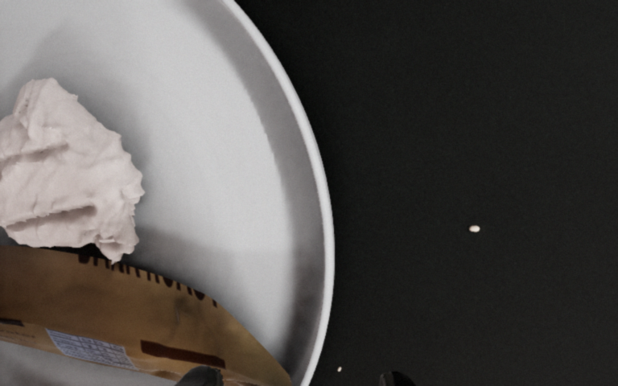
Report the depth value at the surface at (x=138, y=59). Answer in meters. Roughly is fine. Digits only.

0.18

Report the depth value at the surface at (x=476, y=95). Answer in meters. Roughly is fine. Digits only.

0.15

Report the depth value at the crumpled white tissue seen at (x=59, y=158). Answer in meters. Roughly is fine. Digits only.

0.17

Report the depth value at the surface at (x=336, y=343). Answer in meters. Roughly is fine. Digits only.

0.17

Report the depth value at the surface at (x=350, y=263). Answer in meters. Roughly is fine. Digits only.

0.17

